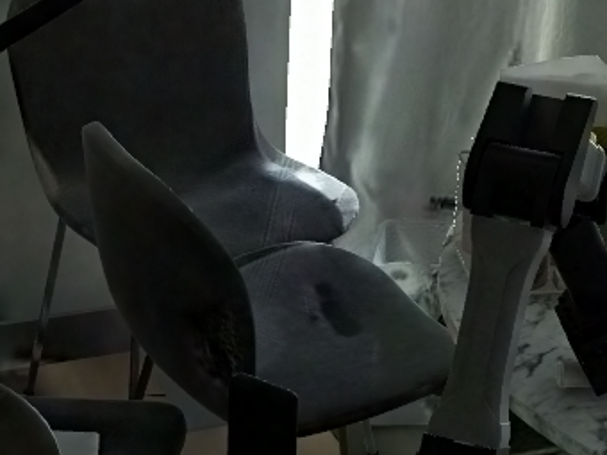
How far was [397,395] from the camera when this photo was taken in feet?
7.791

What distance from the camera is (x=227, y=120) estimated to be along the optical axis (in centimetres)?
311.4

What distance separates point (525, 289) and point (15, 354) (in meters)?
1.922

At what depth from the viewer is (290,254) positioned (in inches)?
107.48

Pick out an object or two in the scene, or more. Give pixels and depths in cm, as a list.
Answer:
- chair [299, 297]: 265.7 cm

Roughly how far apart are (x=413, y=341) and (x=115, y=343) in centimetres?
96.1

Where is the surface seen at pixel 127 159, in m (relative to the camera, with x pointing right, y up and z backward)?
(-0.216, 0.083, -2.243)

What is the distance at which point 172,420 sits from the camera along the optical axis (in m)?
2.311

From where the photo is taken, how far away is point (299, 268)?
270.8 centimetres

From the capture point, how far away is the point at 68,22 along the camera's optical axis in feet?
9.746

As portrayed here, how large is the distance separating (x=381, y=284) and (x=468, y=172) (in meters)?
1.196

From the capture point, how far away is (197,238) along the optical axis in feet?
7.124

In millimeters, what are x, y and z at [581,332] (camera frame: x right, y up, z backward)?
(288, -109, -1822)

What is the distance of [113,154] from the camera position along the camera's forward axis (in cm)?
226.0
